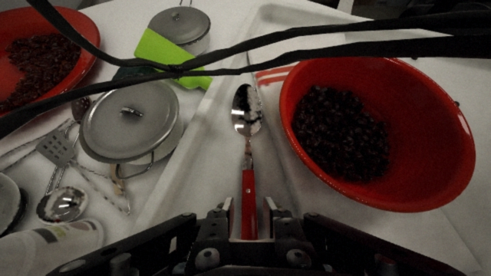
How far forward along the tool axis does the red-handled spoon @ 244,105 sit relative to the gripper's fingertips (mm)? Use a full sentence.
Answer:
Measured along the approach axis, the fingertips are short of the red-handled spoon @ 244,105 by 36 millimeters.
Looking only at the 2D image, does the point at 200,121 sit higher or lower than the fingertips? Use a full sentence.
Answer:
In the 2D image, the point at 200,121 appears higher than the fingertips.
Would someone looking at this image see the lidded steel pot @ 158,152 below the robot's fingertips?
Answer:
No.
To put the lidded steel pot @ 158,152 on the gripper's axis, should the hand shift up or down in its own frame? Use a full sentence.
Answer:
In the end effector's frame, pointing straight at the lidded steel pot @ 158,152 requires the gripper to move up.
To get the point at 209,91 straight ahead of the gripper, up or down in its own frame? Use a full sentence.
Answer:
In the tool frame, pointing straight at the point at 209,91 requires the gripper to move up.
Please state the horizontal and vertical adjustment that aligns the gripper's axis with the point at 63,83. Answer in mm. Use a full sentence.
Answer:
The alignment correction needed for the point at 63,83 in the gripper's frame is 251 millimeters to the left and 148 millimeters up.
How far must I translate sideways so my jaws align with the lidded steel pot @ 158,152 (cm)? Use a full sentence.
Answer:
The left-right offset of the lidded steel pot @ 158,152 with respect to the end effector is 9.9 centimeters to the left.
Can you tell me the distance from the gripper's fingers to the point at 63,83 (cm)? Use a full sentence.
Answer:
The gap from the gripper tips to the point at 63,83 is around 29.5 centimeters.
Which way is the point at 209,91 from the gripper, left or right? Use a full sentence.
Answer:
Relative to the end effector, the point at 209,91 falls on the left.
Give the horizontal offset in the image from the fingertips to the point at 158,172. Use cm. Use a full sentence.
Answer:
Relative to the jaws, the side-to-side position of the point at 158,172 is 10.6 centimeters to the left.
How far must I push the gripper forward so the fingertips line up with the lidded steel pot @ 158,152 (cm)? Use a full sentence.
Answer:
The forward distance from the fingertips along the tool axis to the lidded steel pot @ 158,152 is 1.4 centimeters.
